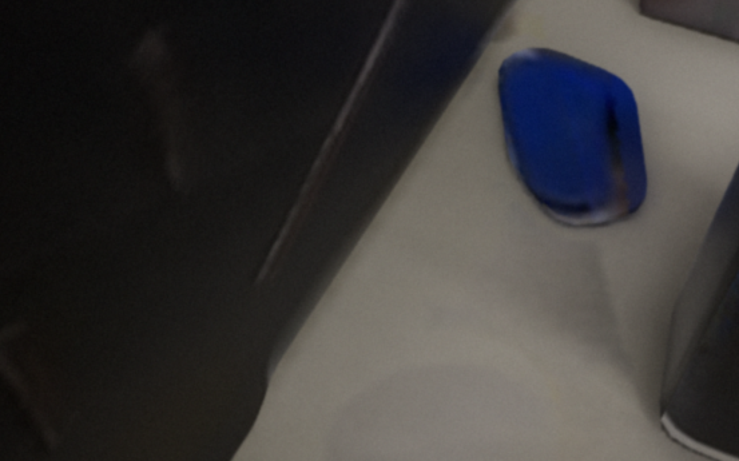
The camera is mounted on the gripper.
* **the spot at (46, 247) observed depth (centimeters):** 9.6
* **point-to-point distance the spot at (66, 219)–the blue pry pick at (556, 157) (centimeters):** 10.3
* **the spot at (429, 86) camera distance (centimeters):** 17.4
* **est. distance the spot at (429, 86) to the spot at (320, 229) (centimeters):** 3.1
